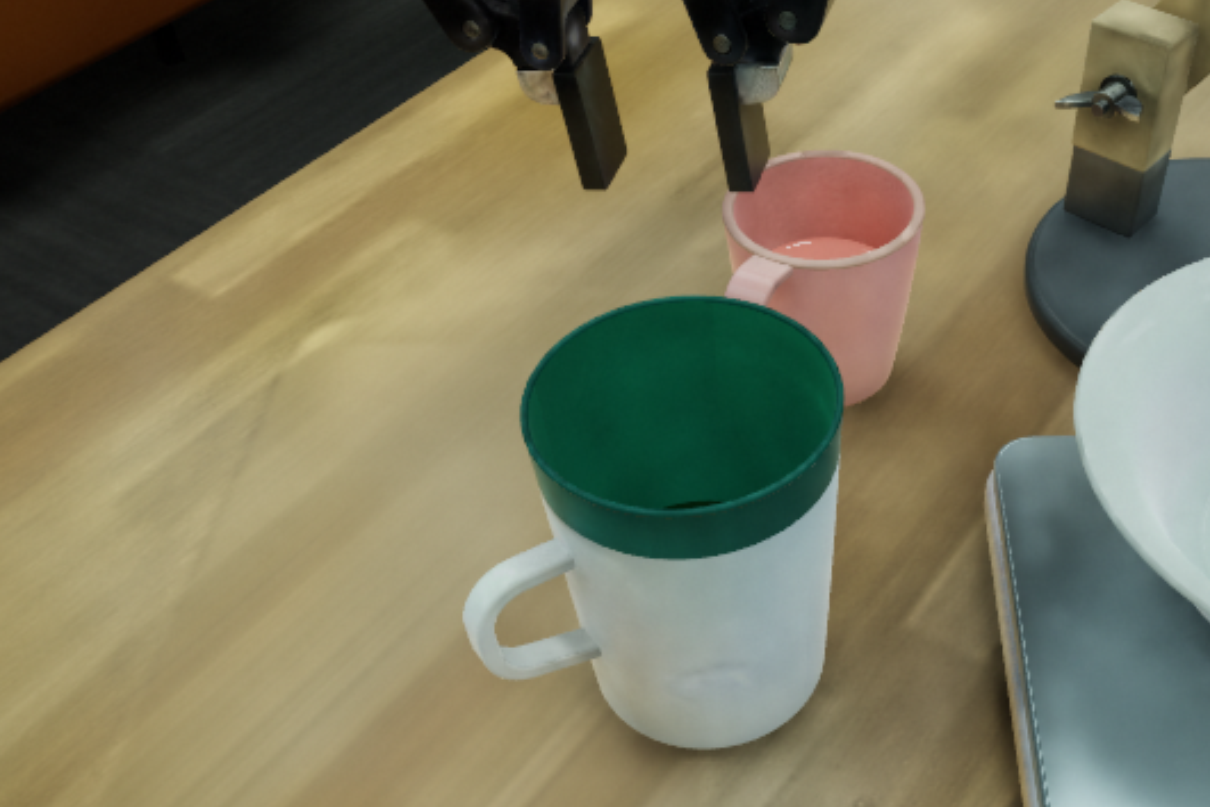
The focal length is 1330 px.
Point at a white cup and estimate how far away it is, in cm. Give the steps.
Position in the image: (655, 400)
Edge pixels: (621, 717), (736, 298)
Apparent size = sqrt((736 - 621)^2 + (717 - 298)^2) = 434 px
Physical size: about 11.4 cm
Distance = focal length * physical size / apparent size = 1330 * 11.4 / 434 = 34.9 cm
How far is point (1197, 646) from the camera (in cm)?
34.3
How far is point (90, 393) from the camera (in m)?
0.47
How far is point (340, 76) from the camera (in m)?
2.08
